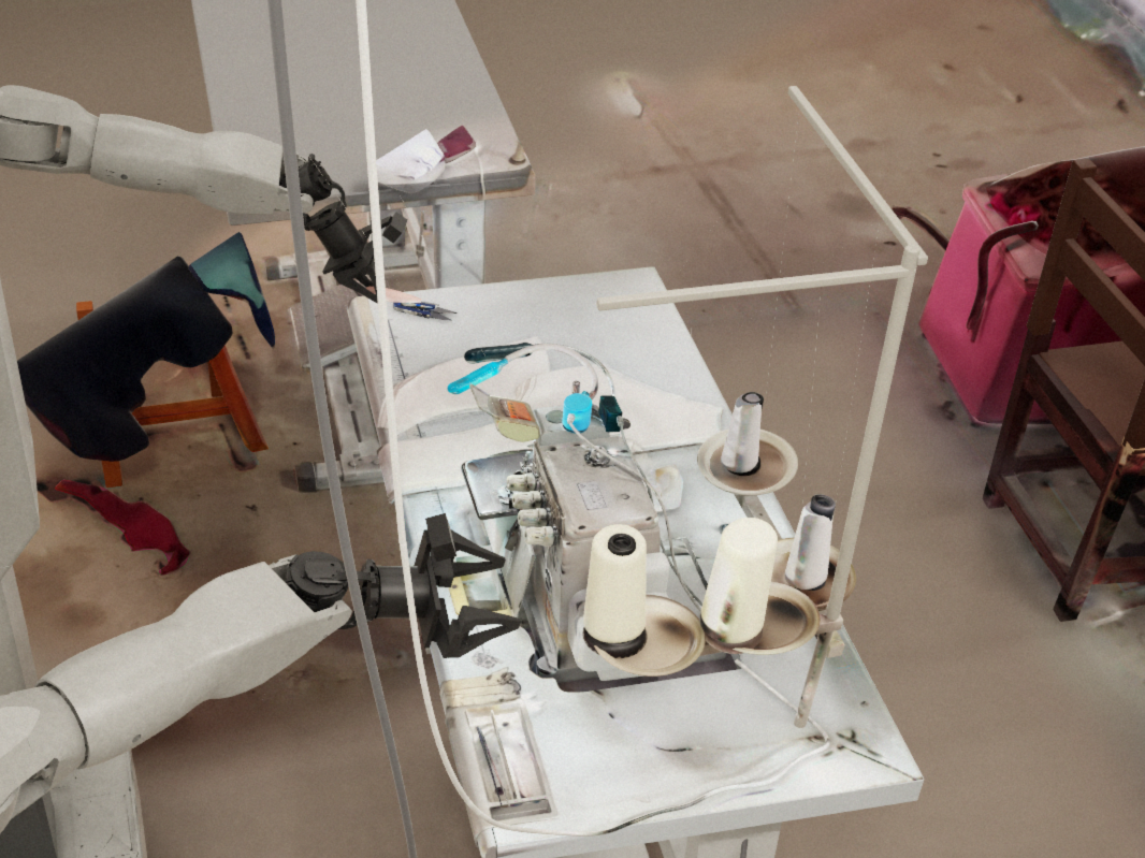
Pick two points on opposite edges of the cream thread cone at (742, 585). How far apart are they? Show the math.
Actual size ~ 6.5 cm
Edge pixels: (709, 580), (768, 590)
Size in pixels = sqrt((768 - 709)**2 + (590 - 580)**2) = 60 px
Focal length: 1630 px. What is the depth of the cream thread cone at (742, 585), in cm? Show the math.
Distance from the camera = focal length * actual size / size in pixels = 1630 * 6.5 / 60 = 176.6 cm
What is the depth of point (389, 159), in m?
2.97
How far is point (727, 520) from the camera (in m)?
2.29
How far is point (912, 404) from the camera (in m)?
3.74
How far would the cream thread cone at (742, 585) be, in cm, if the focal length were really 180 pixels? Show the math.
Distance from the camera = focal length * actual size / size in pixels = 180 * 6.5 / 60 = 19.5 cm
